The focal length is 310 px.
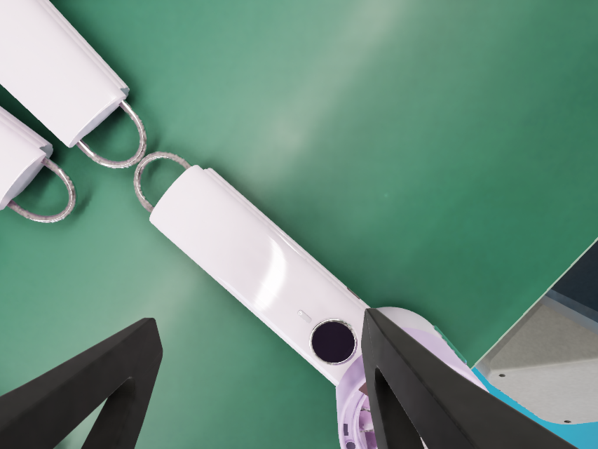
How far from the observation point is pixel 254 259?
5.39 inches

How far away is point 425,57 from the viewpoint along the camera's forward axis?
15.2 cm

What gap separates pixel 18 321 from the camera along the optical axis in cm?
17.4

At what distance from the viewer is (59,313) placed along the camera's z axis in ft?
0.569

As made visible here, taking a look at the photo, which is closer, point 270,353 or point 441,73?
point 441,73

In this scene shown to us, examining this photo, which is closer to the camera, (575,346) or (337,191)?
(337,191)

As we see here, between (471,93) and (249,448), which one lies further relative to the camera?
(249,448)

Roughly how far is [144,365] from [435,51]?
178 millimetres

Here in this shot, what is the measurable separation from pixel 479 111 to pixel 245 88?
0.392 ft

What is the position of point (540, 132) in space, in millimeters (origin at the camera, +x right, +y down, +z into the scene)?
(125, -48, 160)

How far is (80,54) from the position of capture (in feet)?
0.418

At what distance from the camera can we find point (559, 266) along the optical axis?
0.175 m

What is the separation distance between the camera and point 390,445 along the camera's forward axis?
0.065 m

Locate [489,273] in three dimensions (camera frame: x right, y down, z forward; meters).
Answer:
(0.108, 0.028, 0.175)

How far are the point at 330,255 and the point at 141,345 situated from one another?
0.111m

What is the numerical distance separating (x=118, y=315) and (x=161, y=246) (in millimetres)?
49

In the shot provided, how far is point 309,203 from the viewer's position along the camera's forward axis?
16.5 centimetres

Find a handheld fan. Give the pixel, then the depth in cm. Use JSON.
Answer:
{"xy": [249, 258], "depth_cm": 13.7}
